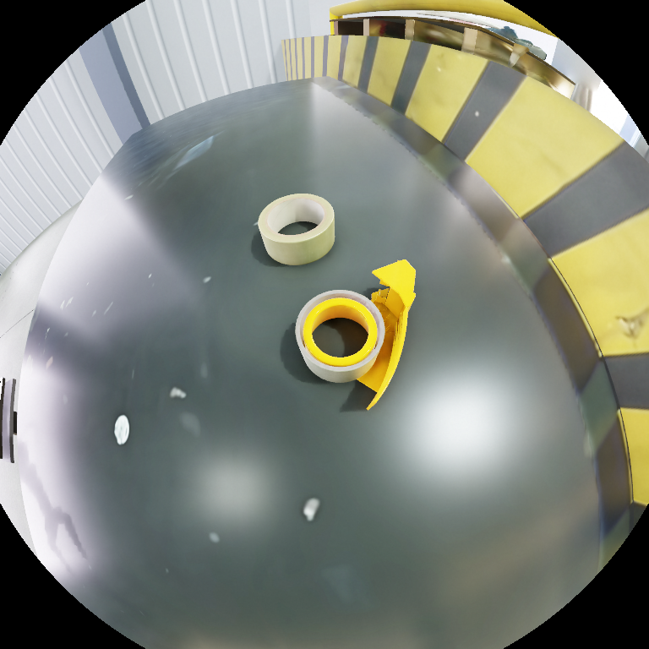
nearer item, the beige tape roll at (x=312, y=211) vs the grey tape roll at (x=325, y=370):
the grey tape roll
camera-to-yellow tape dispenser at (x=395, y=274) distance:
25.2 cm
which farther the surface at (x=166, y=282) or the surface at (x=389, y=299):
the surface at (x=166, y=282)
